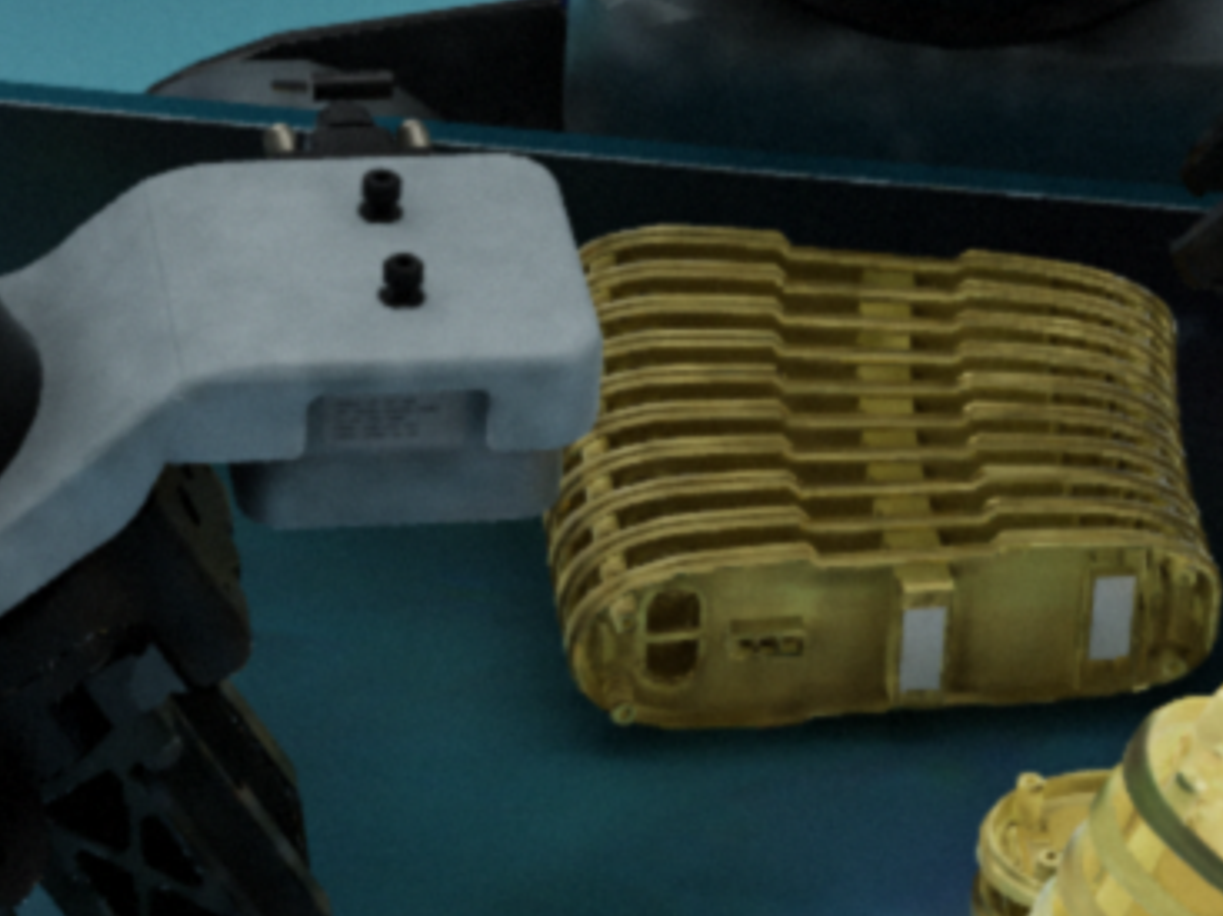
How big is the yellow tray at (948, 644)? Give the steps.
Real size: about 9.9 cm
Opposite edges: (567, 651), (1219, 601)
Apparent size = sqrt((1219 - 567)^2 + (651 - 601)^2) = 654 px
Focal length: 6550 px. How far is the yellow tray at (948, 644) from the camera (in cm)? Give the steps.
Depth = focal length * real size / apparent size = 6550 * 9.9 / 654 = 99.2 cm
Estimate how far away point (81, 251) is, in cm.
84.2
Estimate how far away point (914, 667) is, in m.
0.979
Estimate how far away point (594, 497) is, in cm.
98.6
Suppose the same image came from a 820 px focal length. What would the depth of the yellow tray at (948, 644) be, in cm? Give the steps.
Depth = focal length * real size / apparent size = 820 * 9.9 / 654 = 12.4 cm
